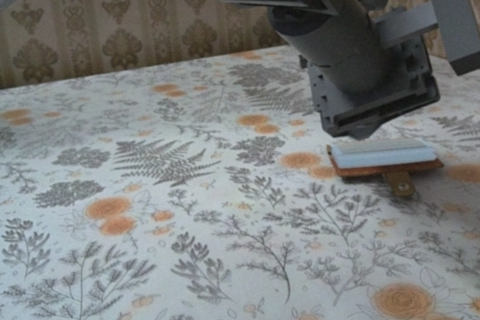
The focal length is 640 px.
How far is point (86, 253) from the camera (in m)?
0.50
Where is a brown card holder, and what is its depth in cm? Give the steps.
Position in the image: (380, 162)
Edges: (336, 172), (444, 164)
Apparent span = sqrt((444 - 336)**2 + (172 - 164)**2) = 108 px
Actual span ~ 10.4 cm
Distance = focal length * actual span / apparent span = 640 * 10.4 / 108 = 61.6 cm
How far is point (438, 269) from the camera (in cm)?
46.2
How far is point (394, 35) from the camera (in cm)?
47.9
